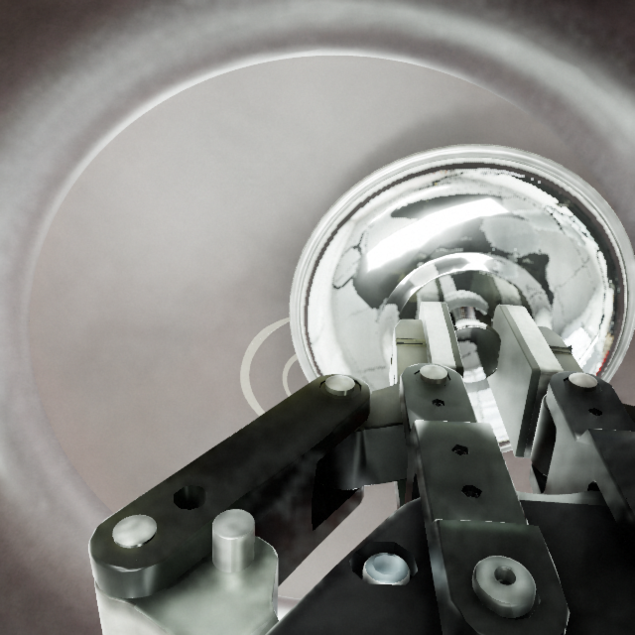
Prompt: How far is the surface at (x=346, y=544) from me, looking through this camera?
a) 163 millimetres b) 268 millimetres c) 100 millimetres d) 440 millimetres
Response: b

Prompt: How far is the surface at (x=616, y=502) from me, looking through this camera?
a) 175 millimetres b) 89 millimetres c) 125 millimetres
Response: b

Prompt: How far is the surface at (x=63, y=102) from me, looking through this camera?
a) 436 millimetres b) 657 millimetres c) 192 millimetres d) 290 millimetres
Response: c

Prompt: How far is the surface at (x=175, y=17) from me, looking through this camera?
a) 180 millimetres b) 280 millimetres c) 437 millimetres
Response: a

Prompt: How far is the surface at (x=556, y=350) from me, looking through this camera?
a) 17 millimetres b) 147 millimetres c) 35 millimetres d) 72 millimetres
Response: b

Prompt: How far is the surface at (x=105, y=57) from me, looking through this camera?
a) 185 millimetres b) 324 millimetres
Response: a

